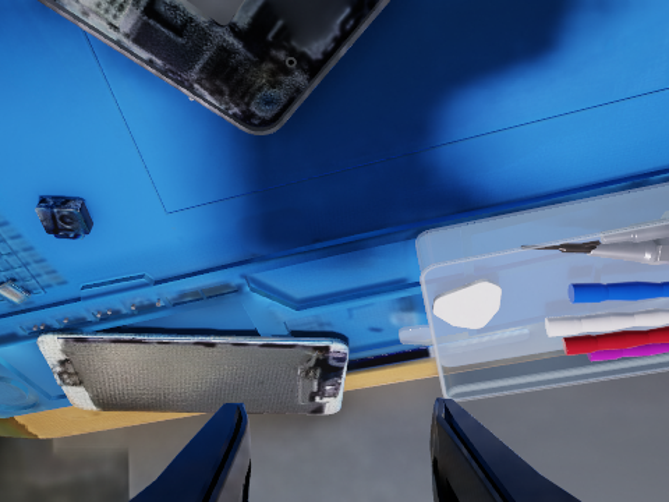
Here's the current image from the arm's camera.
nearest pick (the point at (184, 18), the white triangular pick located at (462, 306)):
point at (184, 18)
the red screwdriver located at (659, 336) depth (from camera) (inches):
10.0
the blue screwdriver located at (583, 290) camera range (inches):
9.2
